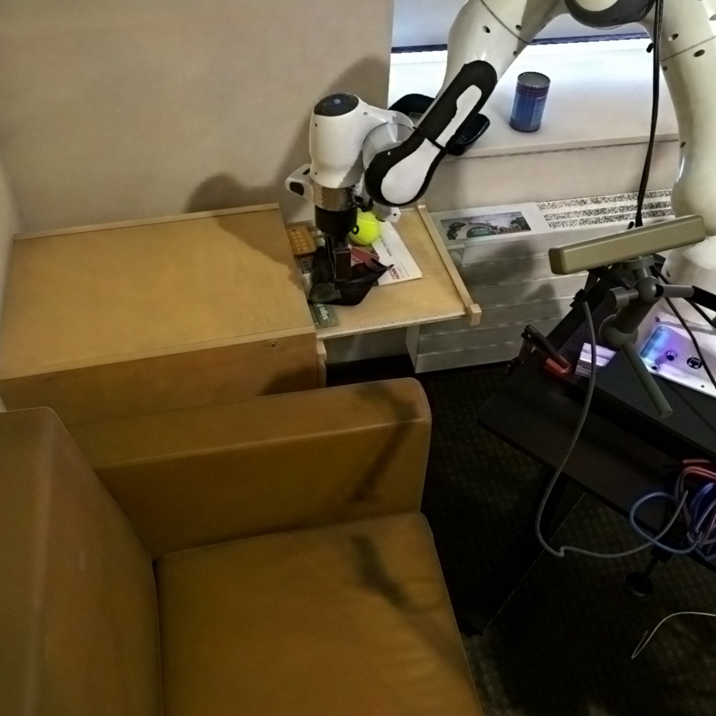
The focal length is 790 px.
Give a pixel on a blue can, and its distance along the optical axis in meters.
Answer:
(532, 118), 1.803 meters

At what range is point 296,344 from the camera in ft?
4.734

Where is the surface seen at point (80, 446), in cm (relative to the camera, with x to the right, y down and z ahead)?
(-45.4, 14.5, 129.4)

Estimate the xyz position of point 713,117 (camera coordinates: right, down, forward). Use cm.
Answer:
(46.9, -31.7, 104.1)

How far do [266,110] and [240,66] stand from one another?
108mm

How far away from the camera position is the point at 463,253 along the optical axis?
1.830 m

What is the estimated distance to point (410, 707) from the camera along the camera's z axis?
4.177 feet

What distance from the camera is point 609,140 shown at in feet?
6.008

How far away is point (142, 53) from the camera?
58.47 inches

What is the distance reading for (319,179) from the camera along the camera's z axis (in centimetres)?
129.3

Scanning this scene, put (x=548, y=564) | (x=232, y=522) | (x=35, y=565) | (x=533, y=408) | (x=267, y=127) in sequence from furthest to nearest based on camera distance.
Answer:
(x=548, y=564) → (x=267, y=127) → (x=232, y=522) → (x=533, y=408) → (x=35, y=565)

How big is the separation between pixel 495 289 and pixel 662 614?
2.855ft

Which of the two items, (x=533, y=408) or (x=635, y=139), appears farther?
(x=635, y=139)

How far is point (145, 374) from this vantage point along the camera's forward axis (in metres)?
1.403

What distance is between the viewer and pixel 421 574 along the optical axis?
144.3 cm

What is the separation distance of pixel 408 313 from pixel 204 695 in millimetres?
762

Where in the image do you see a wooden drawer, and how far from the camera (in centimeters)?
[428,302], 155.1 centimeters

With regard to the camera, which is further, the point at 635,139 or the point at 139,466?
the point at 635,139

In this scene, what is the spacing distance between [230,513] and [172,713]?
34.1 centimetres
